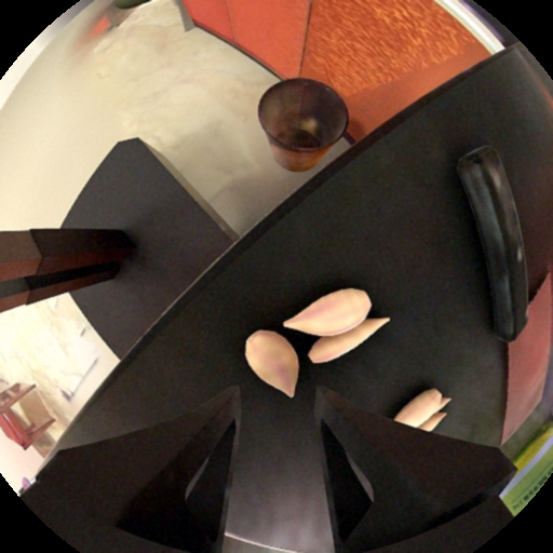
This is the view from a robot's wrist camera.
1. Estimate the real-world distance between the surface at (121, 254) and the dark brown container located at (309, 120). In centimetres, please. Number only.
76.8
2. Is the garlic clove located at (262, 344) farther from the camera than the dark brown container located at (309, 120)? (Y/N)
N
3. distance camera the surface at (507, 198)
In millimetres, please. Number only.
68
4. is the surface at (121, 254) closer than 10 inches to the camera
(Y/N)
N
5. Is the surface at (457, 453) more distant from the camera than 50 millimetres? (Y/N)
N
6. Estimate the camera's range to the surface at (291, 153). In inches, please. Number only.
23.7
